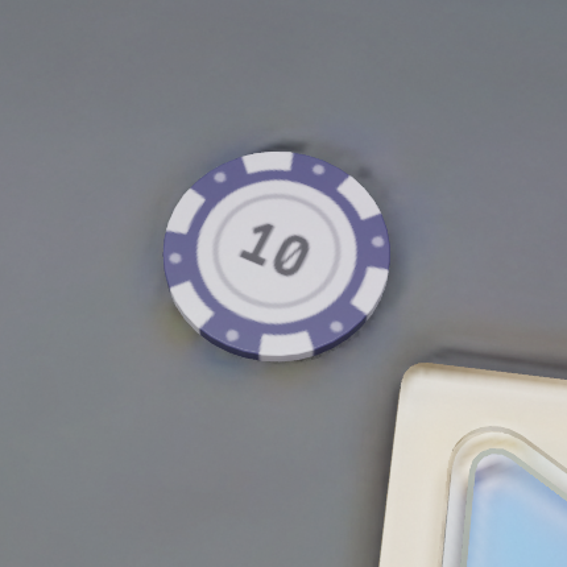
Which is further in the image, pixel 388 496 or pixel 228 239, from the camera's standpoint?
pixel 228 239

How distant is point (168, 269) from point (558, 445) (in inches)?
2.84

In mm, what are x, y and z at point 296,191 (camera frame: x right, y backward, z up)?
(2, -238, 16)

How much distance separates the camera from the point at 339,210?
9.31 inches

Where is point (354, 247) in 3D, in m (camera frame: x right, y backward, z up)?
(0.012, -0.234, 0.006)

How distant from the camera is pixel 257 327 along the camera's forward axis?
0.23 m

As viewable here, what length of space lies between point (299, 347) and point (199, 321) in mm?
18

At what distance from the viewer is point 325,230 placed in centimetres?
23.5

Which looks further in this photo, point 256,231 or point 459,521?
point 256,231

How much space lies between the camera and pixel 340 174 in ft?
0.79

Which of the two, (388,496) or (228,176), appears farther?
(228,176)

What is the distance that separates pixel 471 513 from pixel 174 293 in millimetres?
62

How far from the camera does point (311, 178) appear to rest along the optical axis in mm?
239

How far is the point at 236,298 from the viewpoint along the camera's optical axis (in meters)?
0.23

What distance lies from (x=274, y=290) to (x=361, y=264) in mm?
16

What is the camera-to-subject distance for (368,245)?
0.23 metres

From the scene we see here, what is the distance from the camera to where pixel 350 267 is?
232mm

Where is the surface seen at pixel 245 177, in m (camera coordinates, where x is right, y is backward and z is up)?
(-0.007, -0.239, 0.019)

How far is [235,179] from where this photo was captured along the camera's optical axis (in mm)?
239

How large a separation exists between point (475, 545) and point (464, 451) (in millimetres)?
15

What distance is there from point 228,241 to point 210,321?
15 millimetres
